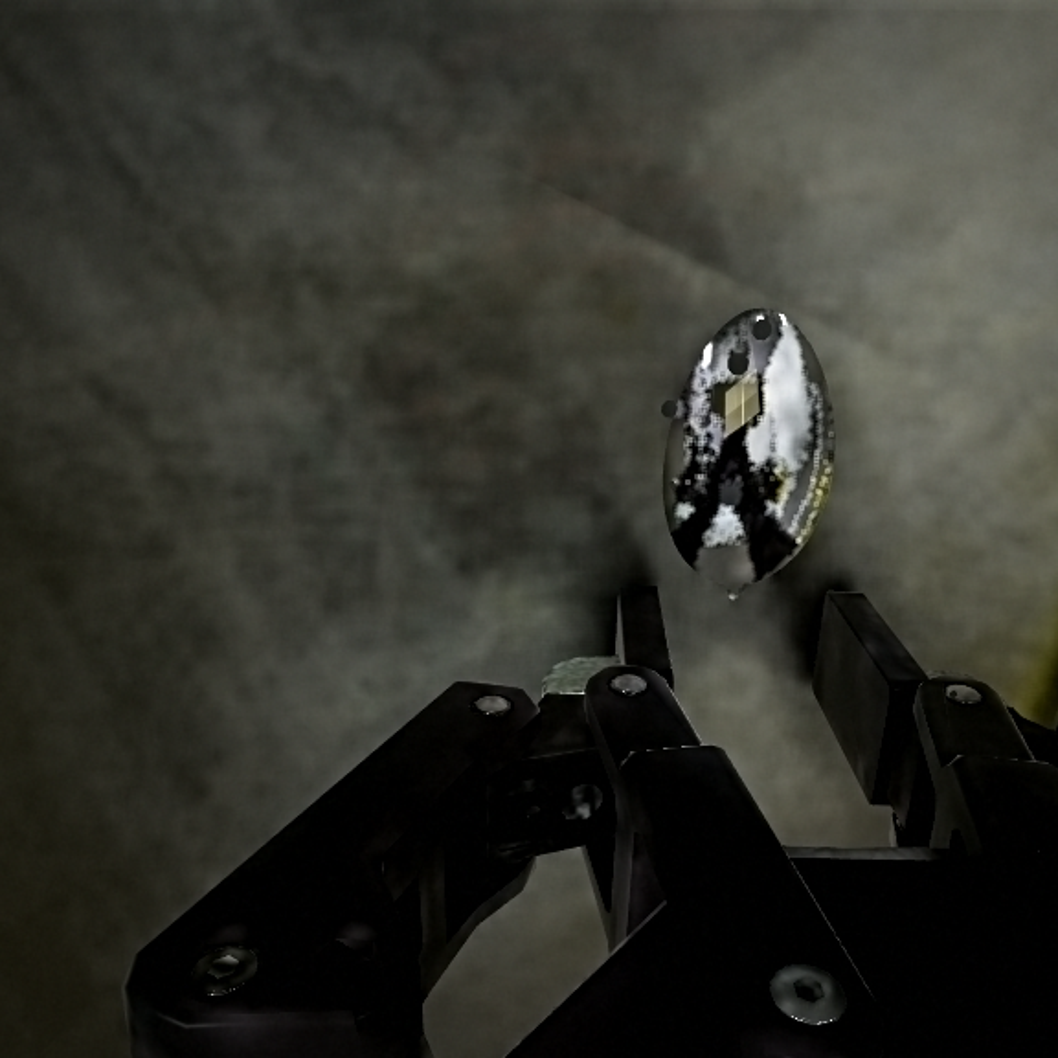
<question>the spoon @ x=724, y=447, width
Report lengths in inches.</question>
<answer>I'd say 1.2 inches.</answer>
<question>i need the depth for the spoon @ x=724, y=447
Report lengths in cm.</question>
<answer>Maybe 15.2 centimeters.</answer>
